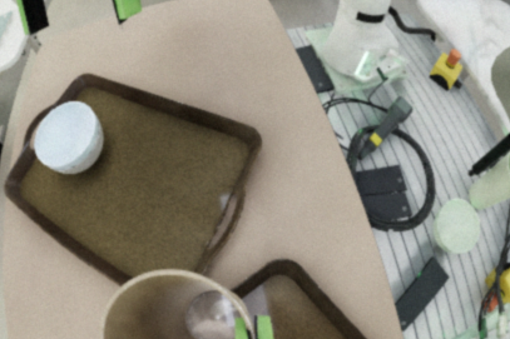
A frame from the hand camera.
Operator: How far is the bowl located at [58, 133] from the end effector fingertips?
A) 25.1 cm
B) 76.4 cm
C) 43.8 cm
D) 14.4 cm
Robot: C
